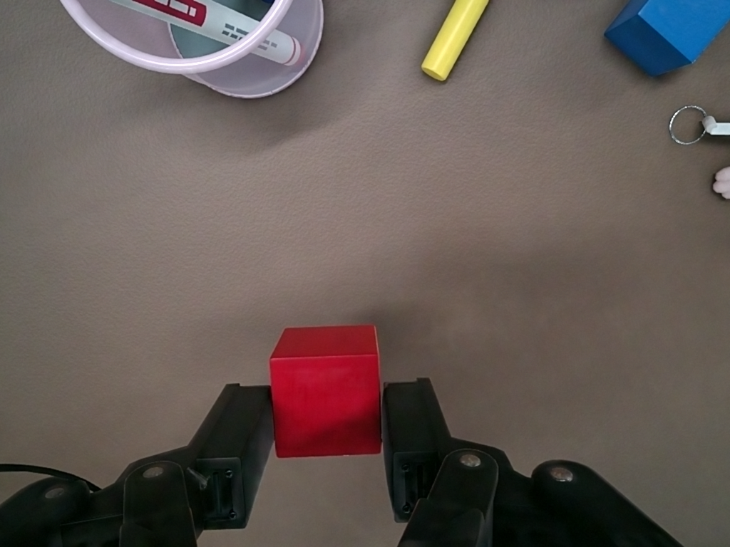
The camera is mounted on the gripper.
Find the distance between the point at 507,529 and the camera. [cm]

10.4cm.

Estimate the camera's range to the pink plush animal keyring @ 719,127. [cm]

25.3cm.

Tell me: the red block @ 317,397 or the point at 702,123, which is nearer the camera?

The red block @ 317,397.

